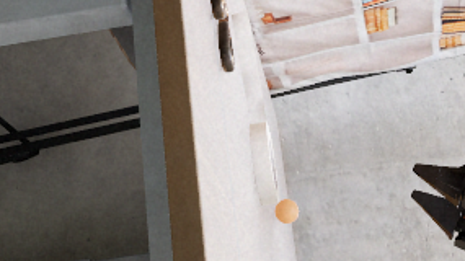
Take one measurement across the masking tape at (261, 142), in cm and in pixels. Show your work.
True size ≈ 26.7 cm
Edges: (242, 11), (269, 203)
Size in pixels = √((269 - 242)² + (203 - 11)²) = 194 px
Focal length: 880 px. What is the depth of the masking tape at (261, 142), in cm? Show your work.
Depth = focal length × true size / size in pixels = 880 × 26.7 / 194 = 121.1 cm
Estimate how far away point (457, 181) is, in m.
1.097
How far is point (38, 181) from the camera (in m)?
2.223
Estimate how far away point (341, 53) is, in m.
1.954
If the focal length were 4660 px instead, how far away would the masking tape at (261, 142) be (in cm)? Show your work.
Depth = focal length × true size / size in pixels = 4660 × 26.7 / 194 = 641.4 cm
